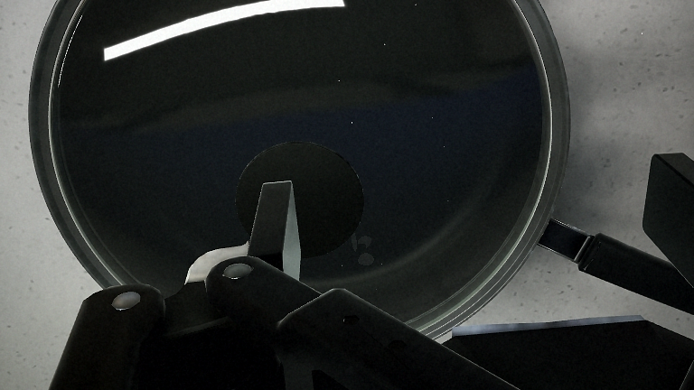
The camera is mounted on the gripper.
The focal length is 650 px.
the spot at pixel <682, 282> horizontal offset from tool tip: 0.159 m to the right
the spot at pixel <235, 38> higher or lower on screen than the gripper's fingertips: higher
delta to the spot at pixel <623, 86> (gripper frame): 0.145 m to the right, 0.041 m down, 0.226 m forward
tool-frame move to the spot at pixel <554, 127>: 0.082 m to the right, 0.044 m down, 0.162 m forward
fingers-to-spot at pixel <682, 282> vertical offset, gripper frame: 0.128 m down
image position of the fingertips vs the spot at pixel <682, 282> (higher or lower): higher
